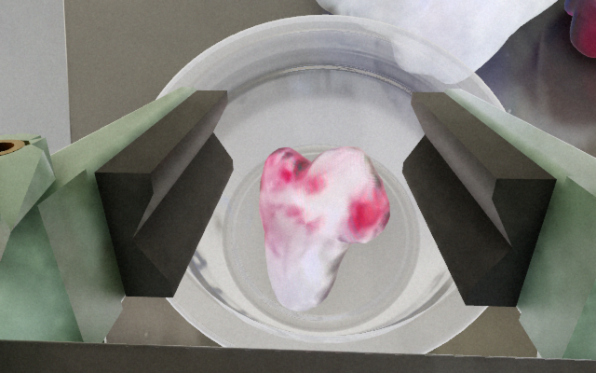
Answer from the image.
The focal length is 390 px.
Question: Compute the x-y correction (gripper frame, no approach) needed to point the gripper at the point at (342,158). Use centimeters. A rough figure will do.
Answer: right: 1, down: 2

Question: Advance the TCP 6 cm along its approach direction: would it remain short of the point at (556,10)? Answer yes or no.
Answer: Yes.

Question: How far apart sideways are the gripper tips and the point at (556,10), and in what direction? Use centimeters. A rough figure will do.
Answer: right: 11

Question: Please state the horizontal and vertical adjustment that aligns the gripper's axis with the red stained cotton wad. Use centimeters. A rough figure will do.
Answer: right: 1, down: 3

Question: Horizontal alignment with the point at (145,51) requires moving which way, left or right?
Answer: left

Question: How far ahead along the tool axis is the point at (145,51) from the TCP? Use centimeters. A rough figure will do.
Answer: 9

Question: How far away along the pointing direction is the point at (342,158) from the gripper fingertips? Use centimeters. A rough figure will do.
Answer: 3

